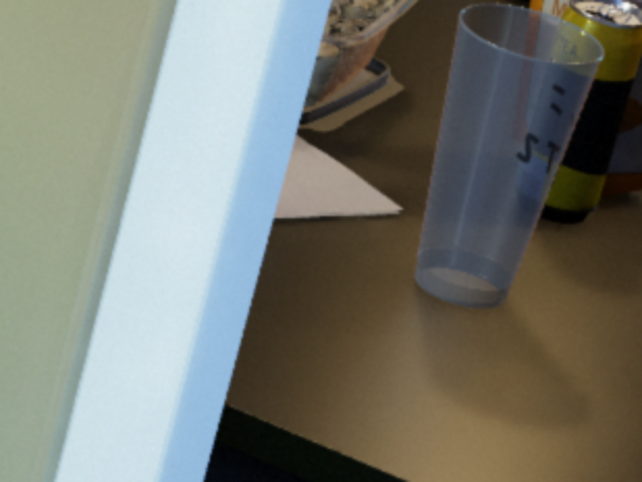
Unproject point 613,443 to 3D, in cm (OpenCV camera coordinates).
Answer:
(17.5, 12.1, 316.1)

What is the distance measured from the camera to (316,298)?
10.678 ft

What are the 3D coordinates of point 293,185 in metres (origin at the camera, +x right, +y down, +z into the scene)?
(-0.017, -0.036, 3.414)

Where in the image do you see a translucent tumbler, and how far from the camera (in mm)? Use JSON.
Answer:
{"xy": [499, 196], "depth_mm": 3263}

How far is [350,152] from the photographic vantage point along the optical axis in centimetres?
350.3

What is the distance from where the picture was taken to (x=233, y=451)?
311.4 cm

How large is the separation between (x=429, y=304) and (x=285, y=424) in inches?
9.94

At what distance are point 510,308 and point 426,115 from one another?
1.048 feet

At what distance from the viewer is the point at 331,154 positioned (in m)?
3.491

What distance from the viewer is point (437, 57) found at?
3723 millimetres

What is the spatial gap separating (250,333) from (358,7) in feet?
1.587

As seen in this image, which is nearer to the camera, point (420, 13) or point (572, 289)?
point (572, 289)

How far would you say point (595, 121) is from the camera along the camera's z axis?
3.446 meters

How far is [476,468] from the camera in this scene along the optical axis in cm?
307.6

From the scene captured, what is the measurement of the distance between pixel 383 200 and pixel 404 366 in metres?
0.257

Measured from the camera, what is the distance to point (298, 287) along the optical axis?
3263 millimetres
